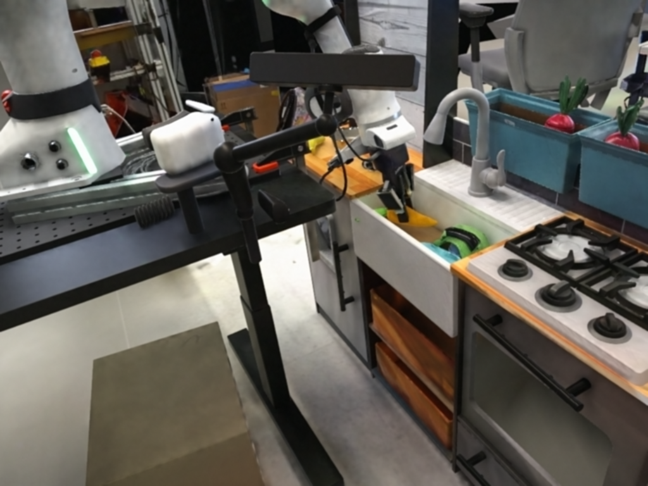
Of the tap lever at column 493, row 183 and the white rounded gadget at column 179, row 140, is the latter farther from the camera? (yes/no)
no

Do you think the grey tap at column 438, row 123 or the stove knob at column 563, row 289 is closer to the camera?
Of the grey tap at column 438, row 123 and the stove knob at column 563, row 289, the one in front from the camera's view is the stove knob.

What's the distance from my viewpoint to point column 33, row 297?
The distance between the lens and point column 33, row 297 is 65.0 cm.

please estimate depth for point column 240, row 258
Point column 240, row 258 has a depth from the camera of 105.2 cm.

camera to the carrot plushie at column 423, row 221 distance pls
The distance between the lens and the carrot plushie at column 423, row 221 is 104.6 cm.

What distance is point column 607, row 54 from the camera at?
The camera is separated from point column 607, row 54 by 180.0 cm.

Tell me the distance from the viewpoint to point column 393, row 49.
The image puts point column 393, row 49 at a depth of 120.3 cm.

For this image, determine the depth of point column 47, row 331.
Point column 47, row 331 is at a depth of 175.0 cm.

